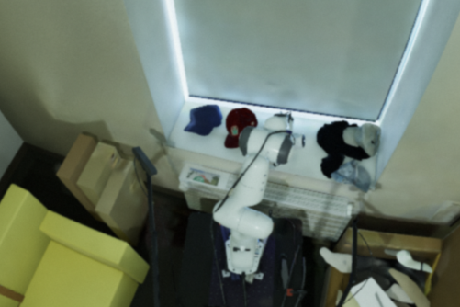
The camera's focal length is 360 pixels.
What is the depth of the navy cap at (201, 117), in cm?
224.7
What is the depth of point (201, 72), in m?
2.146
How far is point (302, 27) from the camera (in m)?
1.740
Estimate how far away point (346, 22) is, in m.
1.652
